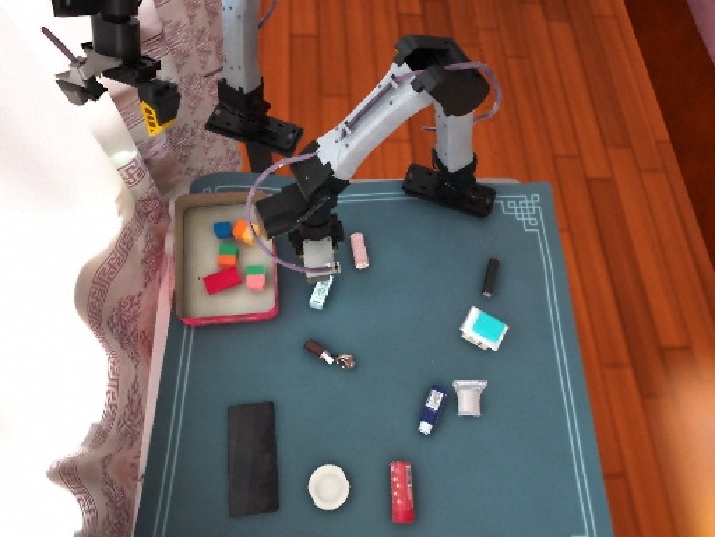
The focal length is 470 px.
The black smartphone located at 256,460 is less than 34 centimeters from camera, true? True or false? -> False.
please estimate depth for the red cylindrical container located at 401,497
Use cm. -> 78.2
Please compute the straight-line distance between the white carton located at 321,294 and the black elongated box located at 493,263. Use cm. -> 36.0
